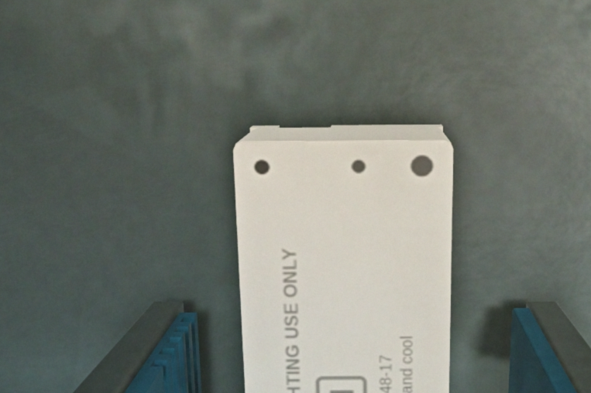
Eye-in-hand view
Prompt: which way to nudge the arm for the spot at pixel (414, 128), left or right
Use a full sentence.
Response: For alignment with the spot at pixel (414, 128), the direction of travel is right.

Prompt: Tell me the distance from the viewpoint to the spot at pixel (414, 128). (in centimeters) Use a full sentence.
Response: From the lens, the spot at pixel (414, 128) is about 12.1cm away.

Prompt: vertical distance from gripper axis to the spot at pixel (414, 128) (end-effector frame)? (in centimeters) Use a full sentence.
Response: In the gripper's frame, the spot at pixel (414, 128) sits relative to its pointing line, up or down, at 4.4cm up.

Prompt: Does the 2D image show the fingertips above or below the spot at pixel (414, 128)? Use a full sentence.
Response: In the 2D image, the fingertips are below the spot at pixel (414, 128).

